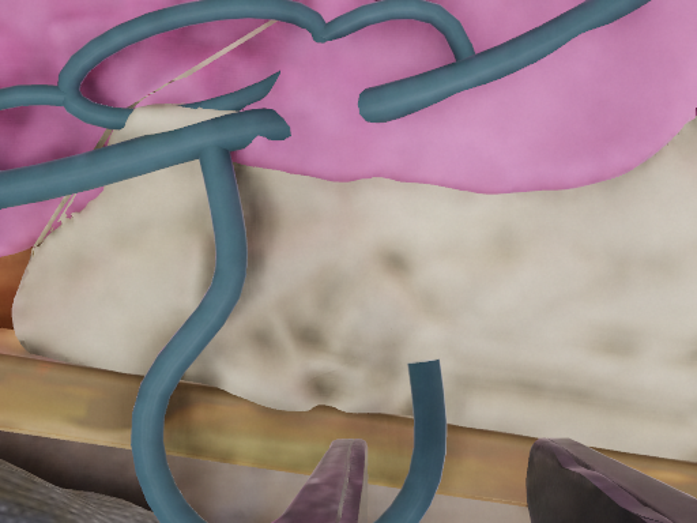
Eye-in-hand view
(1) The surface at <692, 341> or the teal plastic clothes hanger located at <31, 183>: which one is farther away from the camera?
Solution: The surface at <692, 341>.
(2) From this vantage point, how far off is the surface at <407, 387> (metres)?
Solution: 0.169 m.
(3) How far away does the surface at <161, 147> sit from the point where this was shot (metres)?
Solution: 0.144 m.
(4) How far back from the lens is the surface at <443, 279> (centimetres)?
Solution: 16.1 cm.
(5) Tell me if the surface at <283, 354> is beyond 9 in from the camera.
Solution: No.
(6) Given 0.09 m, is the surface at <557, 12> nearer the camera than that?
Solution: No.
